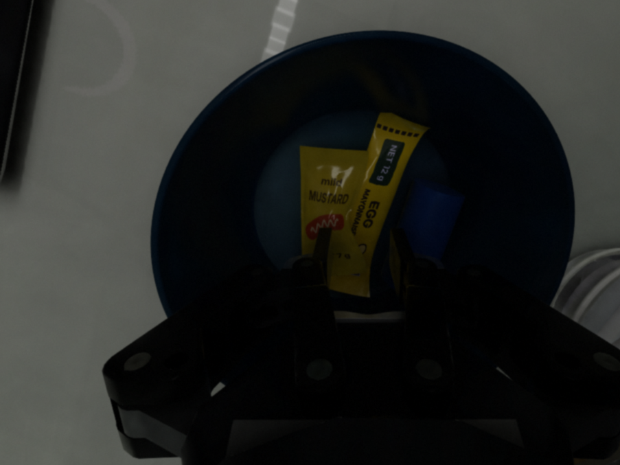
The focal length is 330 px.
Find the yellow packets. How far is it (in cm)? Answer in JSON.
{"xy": [363, 216], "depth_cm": 19.1}
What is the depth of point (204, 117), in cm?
11.3
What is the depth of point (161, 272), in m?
0.128
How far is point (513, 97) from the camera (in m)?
0.129
